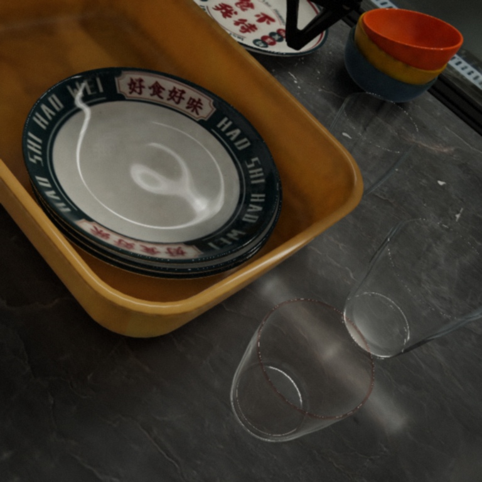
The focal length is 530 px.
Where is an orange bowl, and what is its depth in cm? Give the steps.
Position in the image: (417, 33)
Edge pixels: (362, 17), (454, 54)
Size in pixels = sqrt((454 - 362)**2 + (54 - 17)**2) = 99 px
True size ~ 11.0 cm
Distance from the camera = focal length * true size / size in pixels = 530 * 11.0 / 99 = 58.9 cm
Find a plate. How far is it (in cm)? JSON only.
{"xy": [218, 179], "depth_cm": 44.5}
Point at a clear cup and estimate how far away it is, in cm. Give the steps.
Position in the image: (292, 352)
Edge pixels: (230, 398), (363, 337)
Size in pixels = sqrt((363 - 230)**2 + (398 - 337)**2) = 146 px
True size ~ 9.3 cm
Distance from the camera = focal length * true size / size in pixels = 530 * 9.3 / 146 = 33.8 cm
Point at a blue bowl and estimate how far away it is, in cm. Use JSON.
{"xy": [370, 74], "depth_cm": 59.6}
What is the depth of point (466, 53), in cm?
78.7
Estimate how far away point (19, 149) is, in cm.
41.8
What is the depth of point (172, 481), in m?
0.32
